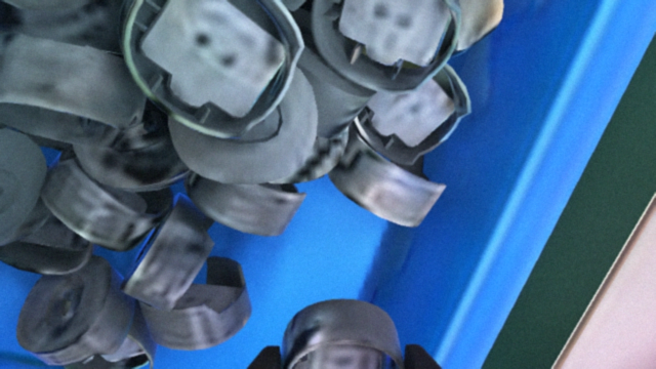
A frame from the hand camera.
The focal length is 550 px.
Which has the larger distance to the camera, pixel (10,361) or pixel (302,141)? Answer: Pixel (10,361).
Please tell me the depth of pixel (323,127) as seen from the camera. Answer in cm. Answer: 11 centimeters.
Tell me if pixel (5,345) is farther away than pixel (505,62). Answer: Yes.
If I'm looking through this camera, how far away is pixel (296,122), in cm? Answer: 10 centimeters.
